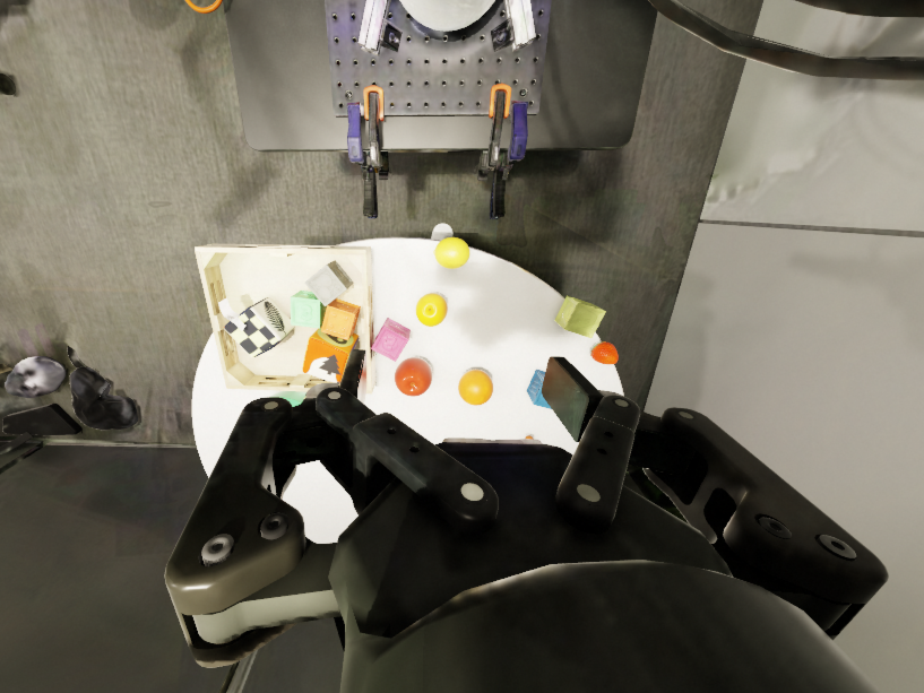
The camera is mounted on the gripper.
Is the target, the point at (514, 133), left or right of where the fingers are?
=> right
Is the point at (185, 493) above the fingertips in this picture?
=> no
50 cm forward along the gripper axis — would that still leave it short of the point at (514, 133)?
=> no
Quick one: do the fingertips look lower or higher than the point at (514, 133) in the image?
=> lower
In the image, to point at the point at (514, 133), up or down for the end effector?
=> up
